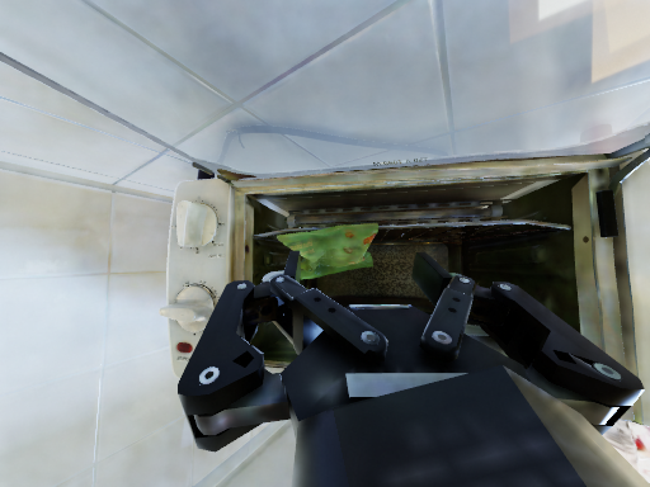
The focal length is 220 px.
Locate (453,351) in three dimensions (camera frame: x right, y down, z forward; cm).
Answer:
(4.2, 3.5, 7.1)

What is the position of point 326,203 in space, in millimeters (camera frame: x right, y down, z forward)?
(2, -49, 270)

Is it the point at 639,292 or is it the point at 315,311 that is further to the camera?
the point at 639,292

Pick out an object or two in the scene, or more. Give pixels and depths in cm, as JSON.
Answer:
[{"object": "oven rack", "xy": [530, 222], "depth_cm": 16.3}, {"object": "green packet", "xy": [349, 255], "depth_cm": 19.4}]

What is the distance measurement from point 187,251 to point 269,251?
0.080 meters

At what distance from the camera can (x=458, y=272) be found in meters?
0.354

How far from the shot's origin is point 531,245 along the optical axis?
208 mm

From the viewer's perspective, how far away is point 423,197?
0.803 ft

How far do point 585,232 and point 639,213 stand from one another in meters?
0.025

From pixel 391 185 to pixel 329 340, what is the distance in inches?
5.32

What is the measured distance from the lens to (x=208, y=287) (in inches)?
7.58

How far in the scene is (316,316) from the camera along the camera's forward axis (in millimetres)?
85

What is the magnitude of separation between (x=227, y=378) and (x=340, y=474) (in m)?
0.041

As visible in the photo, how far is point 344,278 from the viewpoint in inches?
15.82

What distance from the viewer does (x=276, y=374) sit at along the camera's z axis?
75 millimetres

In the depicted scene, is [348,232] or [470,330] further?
[470,330]

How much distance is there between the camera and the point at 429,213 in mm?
264
